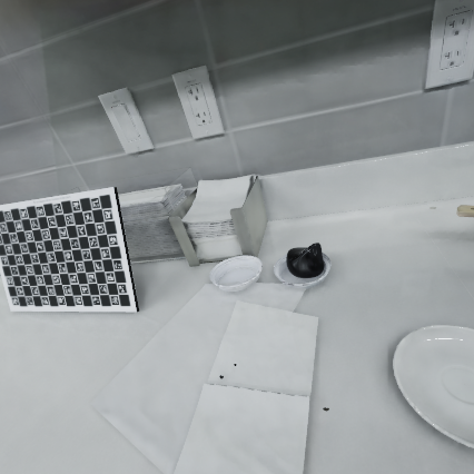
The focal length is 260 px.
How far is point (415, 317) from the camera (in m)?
0.321
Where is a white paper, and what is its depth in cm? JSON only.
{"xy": [240, 414], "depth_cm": 26.0}
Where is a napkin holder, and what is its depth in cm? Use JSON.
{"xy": [254, 220], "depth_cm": 50.0}
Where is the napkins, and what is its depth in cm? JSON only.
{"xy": [224, 198], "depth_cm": 52.9}
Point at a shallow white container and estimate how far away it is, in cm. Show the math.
Position in the image: (254, 265)
Edges: (210, 273), (258, 273)
Size in pixels = 258 - 210 = 48 px
Real size ≈ 8.6 cm
Depth = focal length · real size / size in pixels = 260 · 8.6 / 48 = 46.6 cm
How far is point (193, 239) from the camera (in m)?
0.495
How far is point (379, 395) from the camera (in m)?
0.256
